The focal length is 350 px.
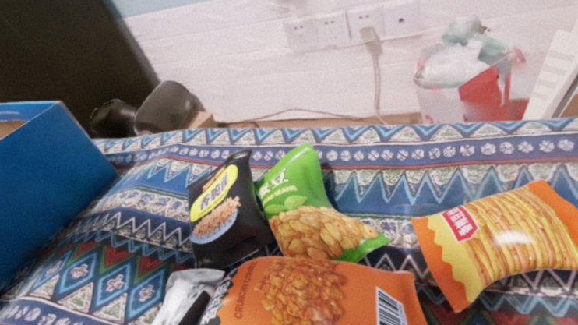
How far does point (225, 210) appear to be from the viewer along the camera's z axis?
0.301 m

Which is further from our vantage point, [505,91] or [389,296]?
[505,91]

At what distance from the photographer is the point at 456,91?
2.066 ft

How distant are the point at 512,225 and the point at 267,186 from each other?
18.9 centimetres

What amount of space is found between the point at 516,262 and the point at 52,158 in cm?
46.1

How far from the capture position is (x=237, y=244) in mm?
310

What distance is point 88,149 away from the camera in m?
0.448

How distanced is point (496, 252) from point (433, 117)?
57.1 cm

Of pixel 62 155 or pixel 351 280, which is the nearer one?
pixel 351 280

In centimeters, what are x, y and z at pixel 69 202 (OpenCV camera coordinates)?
(-25.6, 4.7, 43.2)

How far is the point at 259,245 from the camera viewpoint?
0.299 m

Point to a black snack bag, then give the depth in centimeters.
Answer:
(223,221), 29.8 centimeters

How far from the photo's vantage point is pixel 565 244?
195 millimetres

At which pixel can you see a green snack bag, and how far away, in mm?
(347, 238), 258 mm

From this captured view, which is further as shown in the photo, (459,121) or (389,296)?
(459,121)

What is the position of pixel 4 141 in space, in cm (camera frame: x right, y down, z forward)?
(-28.4, -2.1, 37.2)

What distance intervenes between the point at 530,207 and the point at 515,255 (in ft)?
0.115

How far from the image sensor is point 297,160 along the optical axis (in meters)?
0.321

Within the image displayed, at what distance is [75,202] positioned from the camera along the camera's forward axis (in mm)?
438
